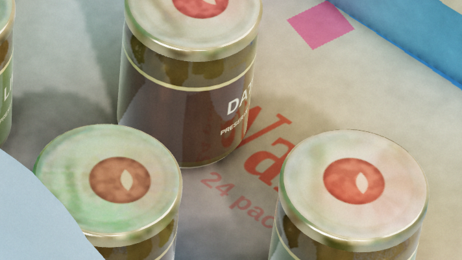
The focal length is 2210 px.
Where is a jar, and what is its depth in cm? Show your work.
Location: (182, 66)
Edge pixels: (121, 55), (254, 68)
Size in the image = √((254 - 121)² + (68 - 55)²) = 134 px
Actual size ≈ 4.7 cm
Depth = focal length × actual size / size in the image = 2210 × 4.7 / 134 = 77.5 cm
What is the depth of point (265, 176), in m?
0.80
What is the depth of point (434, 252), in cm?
77.9
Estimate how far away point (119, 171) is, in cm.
71.5
